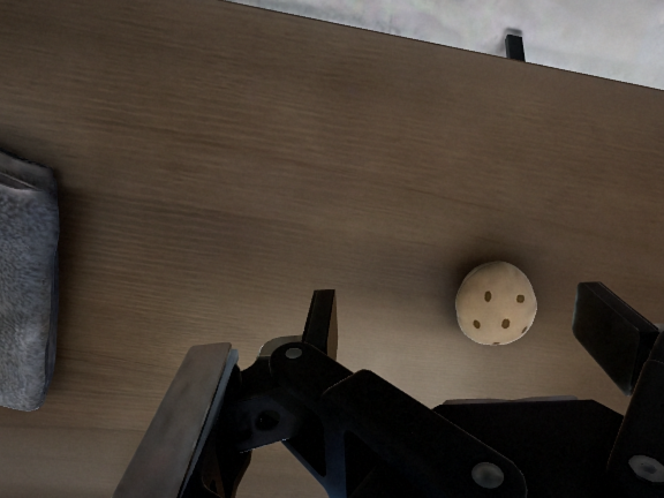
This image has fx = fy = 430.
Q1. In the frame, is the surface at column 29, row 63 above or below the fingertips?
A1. Above.

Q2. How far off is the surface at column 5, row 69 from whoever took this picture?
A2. 209 millimeters.

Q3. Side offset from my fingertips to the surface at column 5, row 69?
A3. Left: 209 millimeters.

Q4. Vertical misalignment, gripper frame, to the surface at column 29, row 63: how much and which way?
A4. Up: 86 millimeters.

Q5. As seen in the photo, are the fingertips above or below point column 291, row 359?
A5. Above.

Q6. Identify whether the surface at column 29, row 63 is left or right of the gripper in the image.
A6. Left.

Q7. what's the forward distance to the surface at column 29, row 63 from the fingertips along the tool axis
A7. 82 millimeters.

